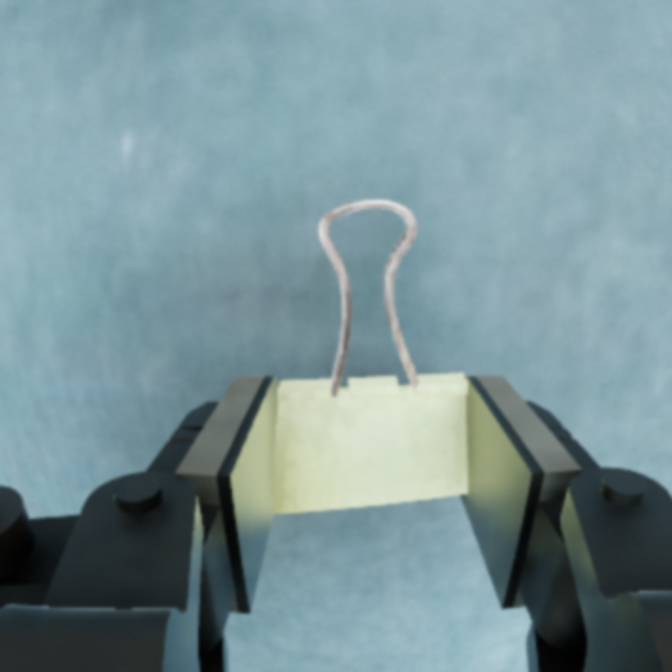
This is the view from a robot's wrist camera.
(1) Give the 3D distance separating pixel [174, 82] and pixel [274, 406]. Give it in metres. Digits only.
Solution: 0.10
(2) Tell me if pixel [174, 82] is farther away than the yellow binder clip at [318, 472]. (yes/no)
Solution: yes
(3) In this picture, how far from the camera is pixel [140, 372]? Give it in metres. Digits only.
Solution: 0.15
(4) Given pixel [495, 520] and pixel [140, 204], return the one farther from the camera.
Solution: pixel [140, 204]
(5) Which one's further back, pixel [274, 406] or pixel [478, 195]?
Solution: pixel [478, 195]
